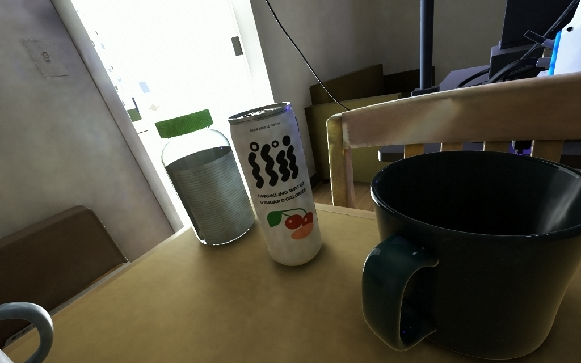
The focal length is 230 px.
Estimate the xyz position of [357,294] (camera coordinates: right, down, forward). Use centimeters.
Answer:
(5.4, 9.2, 18.5)

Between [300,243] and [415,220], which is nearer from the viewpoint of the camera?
[415,220]

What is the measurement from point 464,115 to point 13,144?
44.67 inches

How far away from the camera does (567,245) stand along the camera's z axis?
9.0 cm

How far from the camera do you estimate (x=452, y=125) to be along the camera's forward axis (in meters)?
0.297

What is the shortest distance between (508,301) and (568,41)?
1.606ft

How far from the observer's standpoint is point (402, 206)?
0.189 m

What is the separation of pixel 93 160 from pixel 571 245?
1.134 metres

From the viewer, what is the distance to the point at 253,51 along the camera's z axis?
1481 mm

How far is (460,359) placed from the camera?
0.440 feet

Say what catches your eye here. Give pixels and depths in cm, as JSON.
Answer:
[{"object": "dark green mug", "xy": [501, 289], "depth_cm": 10.6}, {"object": "green lidded container", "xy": [188, 126], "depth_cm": 23.5}, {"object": "jar", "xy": [209, 208], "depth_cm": 25.9}, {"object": "can", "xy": [276, 129], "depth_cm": 16.9}, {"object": "gray blue mug", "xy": [12, 308], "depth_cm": 14.6}]

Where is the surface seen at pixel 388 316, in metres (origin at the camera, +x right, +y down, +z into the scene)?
(0.048, 0.066, 0.112)

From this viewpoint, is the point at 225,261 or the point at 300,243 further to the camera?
the point at 225,261

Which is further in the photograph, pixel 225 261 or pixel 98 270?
pixel 98 270

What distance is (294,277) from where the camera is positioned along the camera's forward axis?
0.216 meters

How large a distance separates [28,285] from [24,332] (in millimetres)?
121

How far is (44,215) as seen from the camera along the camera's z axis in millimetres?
759

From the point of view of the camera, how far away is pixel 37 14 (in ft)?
2.337
